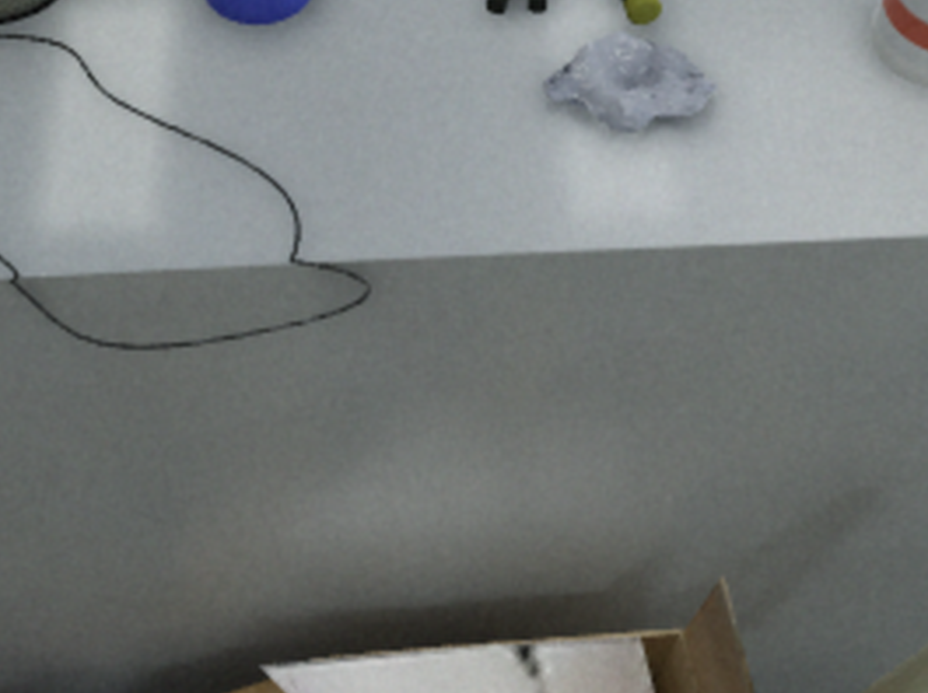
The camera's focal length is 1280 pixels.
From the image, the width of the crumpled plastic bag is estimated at 0.073 m.
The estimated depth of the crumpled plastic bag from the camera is 0.741 m.
